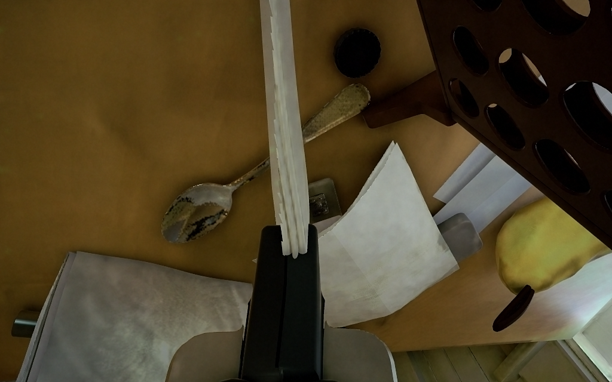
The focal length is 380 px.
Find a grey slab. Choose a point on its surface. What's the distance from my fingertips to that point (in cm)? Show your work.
Where the fingertips would meet: pixel (290, 252), depth ≈ 9.4 cm
Grey slab: pixel (462, 244), depth ≈ 36.4 cm
Ahead = object depth - fingertip depth = 36.4 - 9.4 = 27.0 cm
Right of the fingertips ≈ 15.5 cm
Down from the fingertips ≈ 3.6 cm
Straight-line distance = sqrt(ahead^2 + right^2 + down^2) = sqrt(27.0^2 + 15.5^2 + 3.6^2) = 31.3 cm
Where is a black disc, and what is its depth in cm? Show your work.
Position in the image: (363, 43)
Opposite edges: (339, 70), (374, 34)
Size in pixels = sqrt((374 - 339)^2 + (70 - 34)^2) = 50 px
Actual size ≈ 3.1 cm
Distance = focal length * actual size / size in pixels = 380 * 3.1 / 50 = 23.6 cm
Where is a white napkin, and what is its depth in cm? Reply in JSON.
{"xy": [386, 212], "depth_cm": 29.4}
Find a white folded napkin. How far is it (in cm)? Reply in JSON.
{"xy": [290, 135], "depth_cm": 6.2}
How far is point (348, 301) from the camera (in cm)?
32.3
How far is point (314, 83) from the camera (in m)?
0.261
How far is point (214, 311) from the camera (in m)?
0.321
